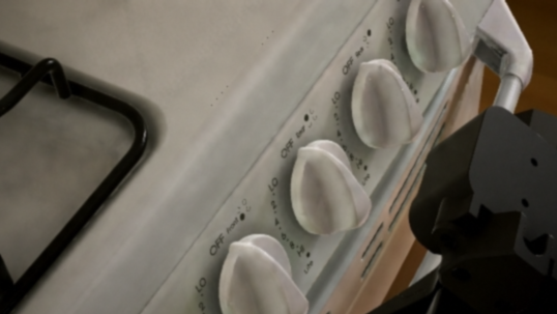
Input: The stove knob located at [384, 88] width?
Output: 3.6 cm.
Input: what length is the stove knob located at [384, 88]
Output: 5.2 cm.
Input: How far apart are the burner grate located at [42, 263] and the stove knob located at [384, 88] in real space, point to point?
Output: 22.0 cm.
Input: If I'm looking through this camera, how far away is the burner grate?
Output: 45.9 cm.
